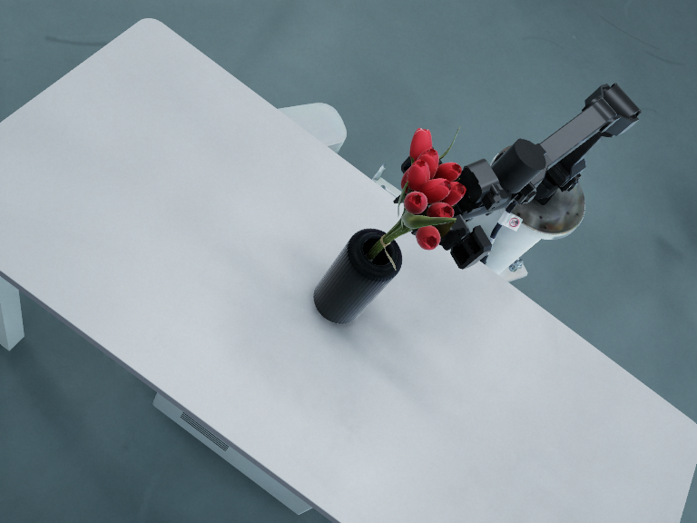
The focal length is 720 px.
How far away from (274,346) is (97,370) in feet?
2.688

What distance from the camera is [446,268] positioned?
4.629 feet

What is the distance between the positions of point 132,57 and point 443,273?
2.395 feet

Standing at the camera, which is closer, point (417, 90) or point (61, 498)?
point (61, 498)

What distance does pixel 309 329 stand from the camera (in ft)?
4.107

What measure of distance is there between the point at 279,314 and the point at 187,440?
753 millimetres

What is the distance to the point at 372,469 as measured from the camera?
46.38 inches

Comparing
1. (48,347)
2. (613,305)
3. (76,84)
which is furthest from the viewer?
(613,305)

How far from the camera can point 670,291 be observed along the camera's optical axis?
265.5 cm

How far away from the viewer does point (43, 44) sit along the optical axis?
2.214 meters

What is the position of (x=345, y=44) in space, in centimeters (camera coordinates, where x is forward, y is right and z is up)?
(265.1, -1.2, 79.8)

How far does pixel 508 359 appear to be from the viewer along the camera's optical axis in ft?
4.479

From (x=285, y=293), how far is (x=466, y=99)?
1713 millimetres

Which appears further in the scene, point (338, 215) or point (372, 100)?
point (372, 100)

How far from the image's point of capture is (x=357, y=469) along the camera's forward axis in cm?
116.9

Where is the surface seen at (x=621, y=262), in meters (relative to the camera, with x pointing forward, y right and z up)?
(2.634, 0.999, -0.005)

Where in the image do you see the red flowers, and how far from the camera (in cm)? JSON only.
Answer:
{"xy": [418, 197], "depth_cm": 90.3}

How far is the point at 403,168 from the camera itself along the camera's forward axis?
109.2 cm
